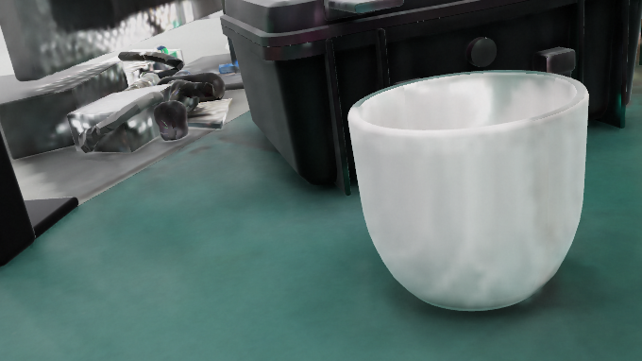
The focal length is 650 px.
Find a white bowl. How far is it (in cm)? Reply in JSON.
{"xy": [441, 190], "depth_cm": 24.1}
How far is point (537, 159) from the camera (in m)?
0.234
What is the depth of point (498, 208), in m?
0.239
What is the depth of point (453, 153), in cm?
23.3
